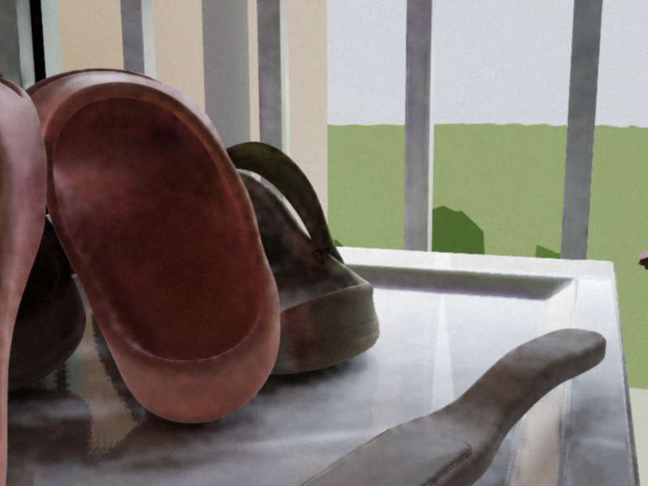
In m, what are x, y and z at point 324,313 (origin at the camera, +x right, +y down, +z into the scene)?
(0.000, 0.032, 0.385)

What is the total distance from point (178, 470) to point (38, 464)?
5.1 cm

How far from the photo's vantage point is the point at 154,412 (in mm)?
340

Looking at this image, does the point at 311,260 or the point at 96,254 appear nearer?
the point at 96,254

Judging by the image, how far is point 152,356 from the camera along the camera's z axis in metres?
0.33

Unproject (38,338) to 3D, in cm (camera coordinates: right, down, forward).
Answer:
(-12.0, 4.0, 36.1)

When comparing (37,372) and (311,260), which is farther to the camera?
(311,260)

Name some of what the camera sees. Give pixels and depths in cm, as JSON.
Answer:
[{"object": "reddish-pink slipper", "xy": [139, 156], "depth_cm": 46.8}]

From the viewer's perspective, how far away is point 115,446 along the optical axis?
12.66 inches

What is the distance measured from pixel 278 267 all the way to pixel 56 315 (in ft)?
0.58

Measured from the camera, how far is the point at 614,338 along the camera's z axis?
41.1 cm

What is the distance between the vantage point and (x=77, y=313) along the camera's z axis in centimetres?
38.7

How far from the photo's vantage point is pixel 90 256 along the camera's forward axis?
0.39 m

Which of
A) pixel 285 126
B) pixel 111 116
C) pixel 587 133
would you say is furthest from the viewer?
pixel 285 126

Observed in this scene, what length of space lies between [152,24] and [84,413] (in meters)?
0.47

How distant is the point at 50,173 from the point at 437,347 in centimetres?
20.5

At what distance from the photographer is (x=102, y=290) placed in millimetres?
362

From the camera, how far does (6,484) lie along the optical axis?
0.29 metres
